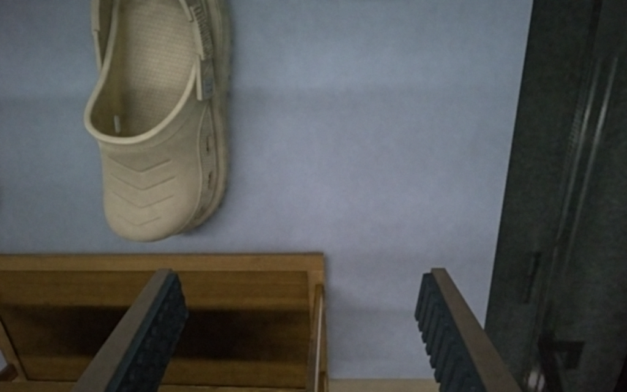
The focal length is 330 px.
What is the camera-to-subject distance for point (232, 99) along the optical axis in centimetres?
33.8

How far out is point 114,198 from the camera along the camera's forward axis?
315mm

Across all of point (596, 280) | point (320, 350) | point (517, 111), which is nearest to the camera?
point (320, 350)

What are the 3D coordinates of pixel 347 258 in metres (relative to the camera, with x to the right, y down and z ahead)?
(0.040, 0.074, 0.393)

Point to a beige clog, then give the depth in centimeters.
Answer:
[158,79], 30.6 centimeters

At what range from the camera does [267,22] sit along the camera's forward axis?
312 millimetres

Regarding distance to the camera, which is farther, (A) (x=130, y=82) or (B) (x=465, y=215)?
(B) (x=465, y=215)

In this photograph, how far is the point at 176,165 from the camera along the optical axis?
29.6 cm

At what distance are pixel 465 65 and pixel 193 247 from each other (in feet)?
1.157

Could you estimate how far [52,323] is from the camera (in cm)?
45.1

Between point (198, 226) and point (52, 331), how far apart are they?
27.5 cm

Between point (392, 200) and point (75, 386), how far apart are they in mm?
325

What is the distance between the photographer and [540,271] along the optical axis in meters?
1.078

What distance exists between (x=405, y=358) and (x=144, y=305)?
0.426 meters

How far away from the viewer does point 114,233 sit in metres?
0.403

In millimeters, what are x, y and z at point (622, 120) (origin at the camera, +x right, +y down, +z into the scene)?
(840, -204, 906)

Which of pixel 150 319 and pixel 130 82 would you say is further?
pixel 130 82

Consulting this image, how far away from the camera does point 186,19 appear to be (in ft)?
0.926
